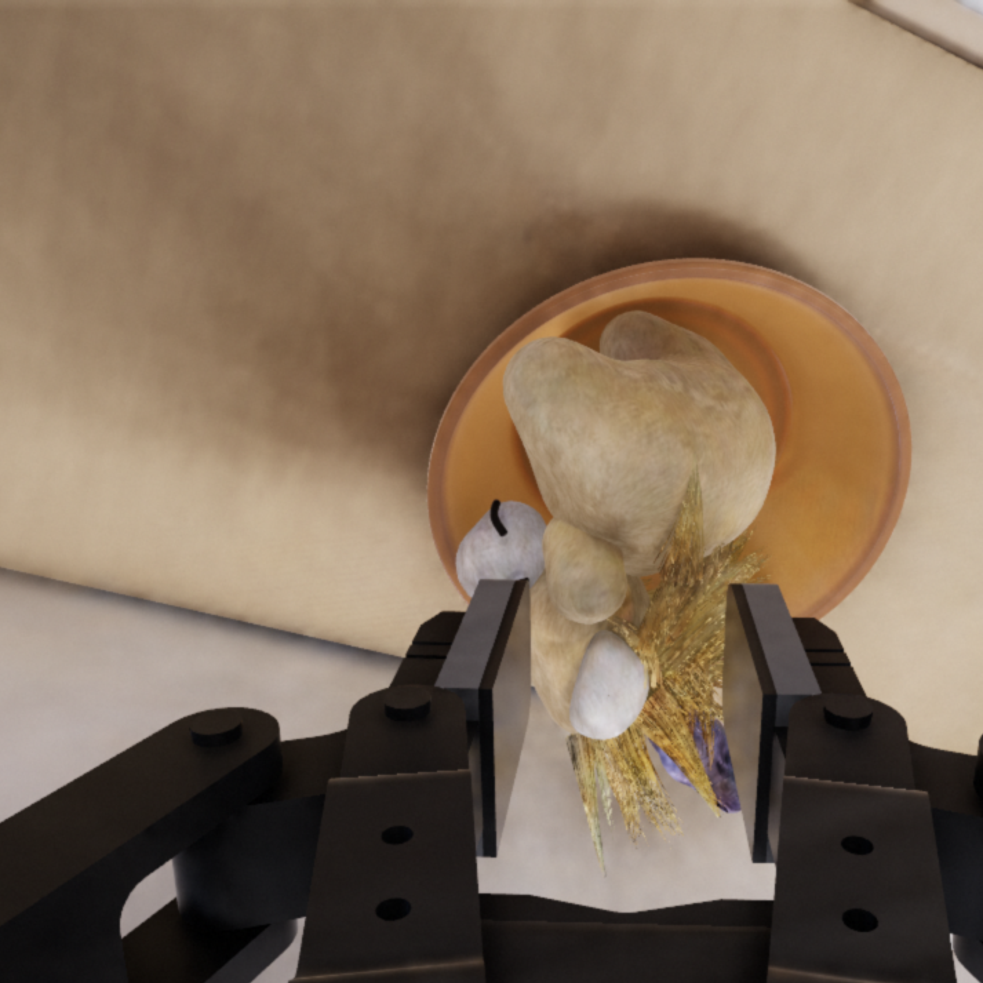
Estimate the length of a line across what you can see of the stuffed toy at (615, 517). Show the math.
Actual span ~ 8.0 cm
Endpoints: (585, 810), (637, 310)
Span in the image = sqrt((637 - 585)**2 + (810 - 310)**2) = 503 px
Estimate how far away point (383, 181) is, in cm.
17.4
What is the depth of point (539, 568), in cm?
17.7
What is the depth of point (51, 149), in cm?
16.6
